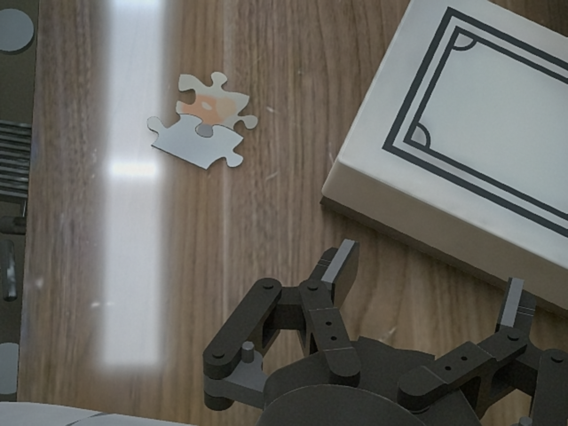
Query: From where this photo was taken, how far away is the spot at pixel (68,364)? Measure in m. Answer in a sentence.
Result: The estimated depth of the spot at pixel (68,364) from the camera is 0.497 m.
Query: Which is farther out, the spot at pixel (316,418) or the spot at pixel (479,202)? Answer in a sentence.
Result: Of the spot at pixel (316,418) and the spot at pixel (479,202), the camera is farther from the spot at pixel (479,202).
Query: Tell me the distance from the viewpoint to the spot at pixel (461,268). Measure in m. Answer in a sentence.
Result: The spot at pixel (461,268) is at a depth of 0.528 m.
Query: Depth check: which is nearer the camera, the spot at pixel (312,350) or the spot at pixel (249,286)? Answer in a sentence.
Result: Checking the spot at pixel (312,350) against the spot at pixel (249,286), the one with less depth is the spot at pixel (312,350).
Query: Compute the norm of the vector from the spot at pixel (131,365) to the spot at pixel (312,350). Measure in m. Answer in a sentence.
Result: Going straight from the spot at pixel (131,365) to the spot at pixel (312,350) covers 0.154 m.
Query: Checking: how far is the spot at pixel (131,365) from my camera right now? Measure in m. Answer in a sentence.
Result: From where the picture was taken, the spot at pixel (131,365) is about 0.500 m away.
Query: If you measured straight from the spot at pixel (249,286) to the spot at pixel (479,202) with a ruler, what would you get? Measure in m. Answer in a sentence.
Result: Going straight from the spot at pixel (249,286) to the spot at pixel (479,202) covers 0.138 m.
